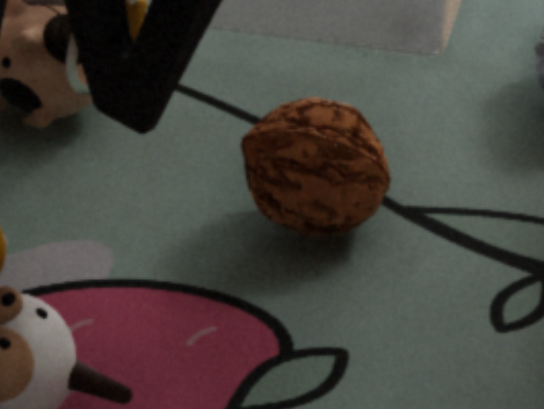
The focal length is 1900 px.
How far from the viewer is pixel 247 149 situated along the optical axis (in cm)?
40.9

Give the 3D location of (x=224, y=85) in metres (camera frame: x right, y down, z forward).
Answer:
(-0.012, -0.029, 0.472)

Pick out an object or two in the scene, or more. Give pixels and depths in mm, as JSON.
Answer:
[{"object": "brown walnut", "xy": [345, 181], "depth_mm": 403}]

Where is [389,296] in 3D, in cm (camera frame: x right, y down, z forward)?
(2.5, 1.9, 39.9)

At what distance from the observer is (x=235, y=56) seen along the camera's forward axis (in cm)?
48.4

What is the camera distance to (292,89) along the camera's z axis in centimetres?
47.0

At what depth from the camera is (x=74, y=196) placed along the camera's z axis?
0.430 m

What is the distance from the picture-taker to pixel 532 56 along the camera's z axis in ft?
1.592

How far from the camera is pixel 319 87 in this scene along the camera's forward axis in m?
0.471

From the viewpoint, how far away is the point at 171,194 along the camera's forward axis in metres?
0.431

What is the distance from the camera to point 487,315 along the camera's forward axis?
0.395 meters
